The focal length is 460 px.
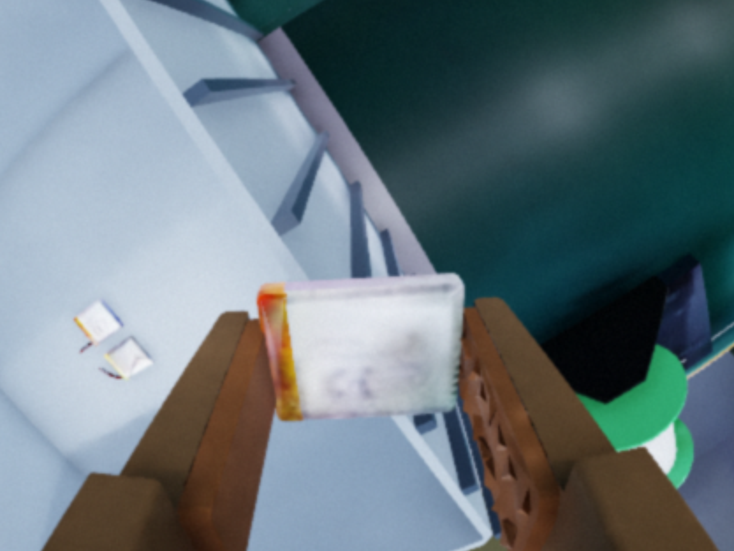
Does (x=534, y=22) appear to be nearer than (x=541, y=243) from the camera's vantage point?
Yes

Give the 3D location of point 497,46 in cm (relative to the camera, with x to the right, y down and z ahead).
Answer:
(6.3, -10.8, 19.6)

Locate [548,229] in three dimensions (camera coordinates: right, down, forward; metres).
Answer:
(0.097, -0.024, 0.234)

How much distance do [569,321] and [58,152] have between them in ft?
0.99

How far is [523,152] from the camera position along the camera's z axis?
0.711 ft

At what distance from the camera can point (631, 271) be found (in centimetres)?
24.6

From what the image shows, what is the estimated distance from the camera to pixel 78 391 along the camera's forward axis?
263 millimetres

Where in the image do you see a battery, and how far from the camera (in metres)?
[361,363], 0.063 metres

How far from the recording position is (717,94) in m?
0.20

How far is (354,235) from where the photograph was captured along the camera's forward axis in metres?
0.15

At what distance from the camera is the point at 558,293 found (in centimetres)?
25.0

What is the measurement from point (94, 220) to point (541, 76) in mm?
242

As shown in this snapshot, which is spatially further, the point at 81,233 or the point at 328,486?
the point at 81,233

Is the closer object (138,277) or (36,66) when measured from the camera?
(36,66)

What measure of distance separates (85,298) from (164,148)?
105mm

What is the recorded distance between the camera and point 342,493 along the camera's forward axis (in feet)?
0.57

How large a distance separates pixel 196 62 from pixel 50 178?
0.584 feet

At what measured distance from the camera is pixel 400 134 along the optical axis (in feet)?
0.70
